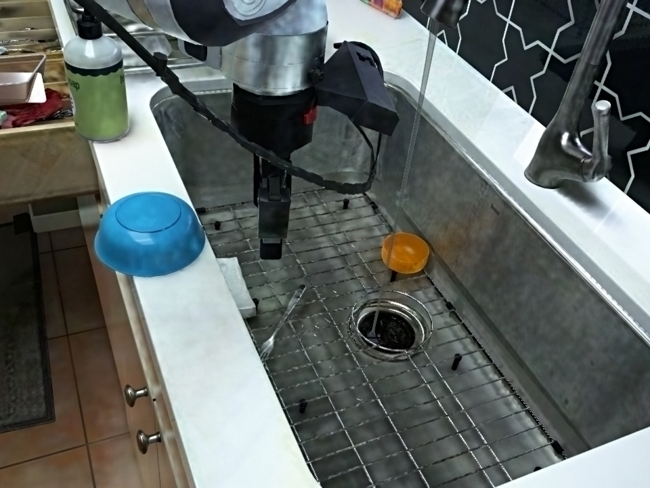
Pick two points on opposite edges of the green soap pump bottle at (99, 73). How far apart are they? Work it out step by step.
True size ≈ 6.8 cm
Endpoints: (67, 79), (123, 70)
Size in the image = √((123 - 67)² + (79 - 70)²) = 57 px
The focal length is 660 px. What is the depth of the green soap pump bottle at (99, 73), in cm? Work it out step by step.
Distance from the camera = focal length · true size / size in the image = 660 · 6.8 / 57 = 78.7 cm
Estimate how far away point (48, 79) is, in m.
1.311
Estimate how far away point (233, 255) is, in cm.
107.2
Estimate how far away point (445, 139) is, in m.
1.004
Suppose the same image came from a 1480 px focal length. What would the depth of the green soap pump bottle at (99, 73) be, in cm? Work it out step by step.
Distance from the camera = focal length · true size / size in the image = 1480 · 6.8 / 57 = 176.6 cm
